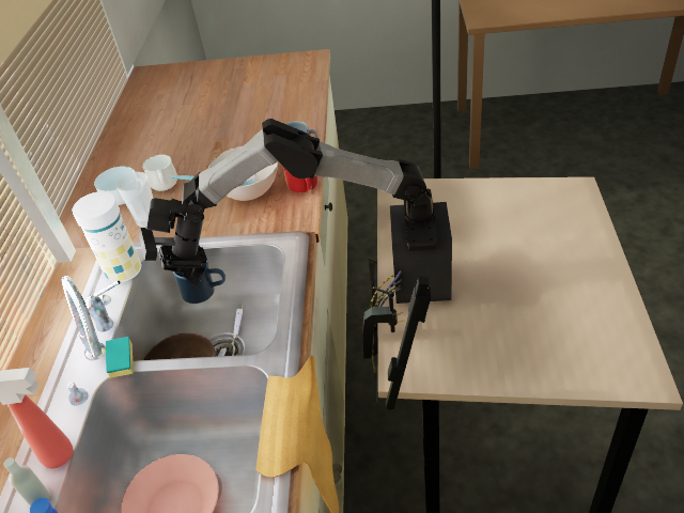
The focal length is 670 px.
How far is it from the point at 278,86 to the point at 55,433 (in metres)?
1.442

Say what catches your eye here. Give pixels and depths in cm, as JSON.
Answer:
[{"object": "dark blue mug", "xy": [186, 293], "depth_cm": 166.0}, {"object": "sponge", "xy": [122, 346], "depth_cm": 148.1}, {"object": "white container", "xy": [114, 260], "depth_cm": 161.6}, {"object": "soap bottle", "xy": [22, 484], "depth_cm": 119.0}, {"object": "red spray bottle", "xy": [43, 428], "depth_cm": 123.9}, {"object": "yellow cloth", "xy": [289, 406], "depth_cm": 134.0}]

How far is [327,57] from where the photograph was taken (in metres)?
2.447

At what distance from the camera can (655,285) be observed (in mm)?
2695

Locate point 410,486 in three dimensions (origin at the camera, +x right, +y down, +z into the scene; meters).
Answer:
(0.224, 0.747, 2.182)

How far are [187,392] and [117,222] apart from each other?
429 mm

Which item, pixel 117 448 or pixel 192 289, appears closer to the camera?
pixel 117 448

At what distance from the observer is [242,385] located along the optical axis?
1.481 m

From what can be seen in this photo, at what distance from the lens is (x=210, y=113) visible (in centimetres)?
224.0

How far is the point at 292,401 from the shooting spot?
1.350 meters

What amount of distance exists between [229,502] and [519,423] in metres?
1.229

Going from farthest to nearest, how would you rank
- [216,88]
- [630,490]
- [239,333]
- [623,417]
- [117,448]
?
[216,88]
[630,490]
[239,333]
[623,417]
[117,448]

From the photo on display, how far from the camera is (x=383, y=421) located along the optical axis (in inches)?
93.32

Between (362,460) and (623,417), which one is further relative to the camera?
(362,460)

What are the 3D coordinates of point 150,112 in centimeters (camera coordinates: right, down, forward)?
(-65.2, -48.8, 228.6)

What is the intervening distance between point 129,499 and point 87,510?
0.092 m

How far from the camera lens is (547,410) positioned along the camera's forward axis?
2333mm

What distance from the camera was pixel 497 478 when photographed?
217.3 centimetres
